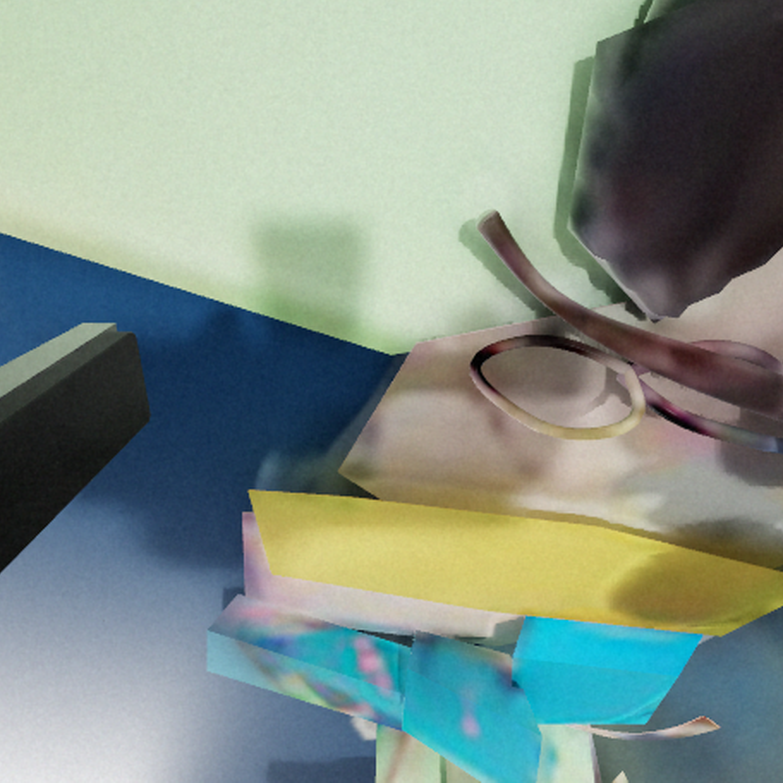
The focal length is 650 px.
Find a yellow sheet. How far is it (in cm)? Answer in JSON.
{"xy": [665, 589], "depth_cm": 28.4}
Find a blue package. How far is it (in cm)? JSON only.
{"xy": [361, 689], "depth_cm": 32.9}
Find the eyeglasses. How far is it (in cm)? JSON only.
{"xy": [770, 383], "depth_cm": 18.5}
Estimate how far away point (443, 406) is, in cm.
20.9
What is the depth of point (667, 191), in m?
0.135
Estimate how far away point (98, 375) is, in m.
0.072
